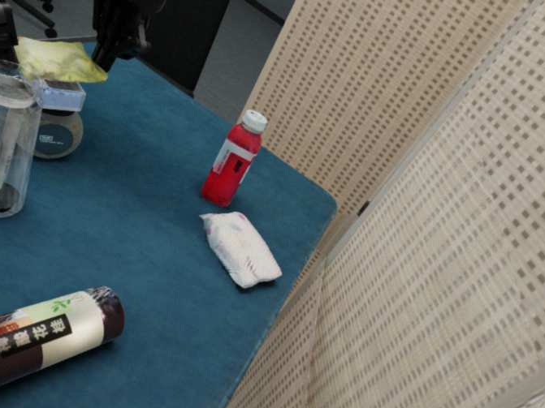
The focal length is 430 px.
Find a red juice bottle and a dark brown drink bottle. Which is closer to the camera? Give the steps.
Red juice bottle: pixel (227, 162), depth ≈ 75.1 cm
Dark brown drink bottle: pixel (19, 333), depth ≈ 39.6 cm
Comparison: 39.6 < 75.1
Answer: dark brown drink bottle
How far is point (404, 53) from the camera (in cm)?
118.0
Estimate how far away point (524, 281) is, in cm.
49.2
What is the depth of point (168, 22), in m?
1.618
